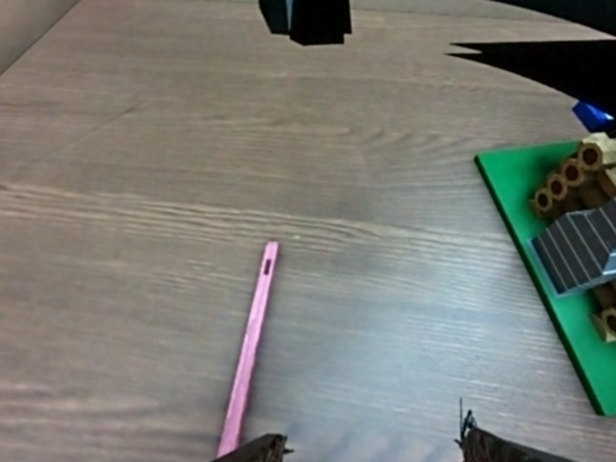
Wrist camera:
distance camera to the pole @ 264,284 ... 269 mm.
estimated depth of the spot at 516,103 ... 339 mm.
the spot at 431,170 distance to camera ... 310 mm.
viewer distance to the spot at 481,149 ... 316 mm.
